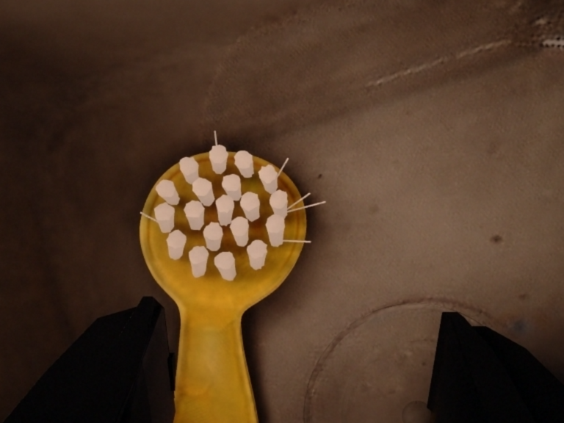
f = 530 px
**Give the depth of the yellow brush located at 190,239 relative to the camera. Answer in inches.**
About 5.0 in from the camera.

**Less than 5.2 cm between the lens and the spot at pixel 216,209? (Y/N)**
N

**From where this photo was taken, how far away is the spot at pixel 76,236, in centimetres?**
It's about 14.2 cm away.

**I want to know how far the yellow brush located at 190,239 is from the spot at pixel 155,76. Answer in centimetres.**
They're about 4.6 cm apart.

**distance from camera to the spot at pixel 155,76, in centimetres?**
Close to 14.1 cm.

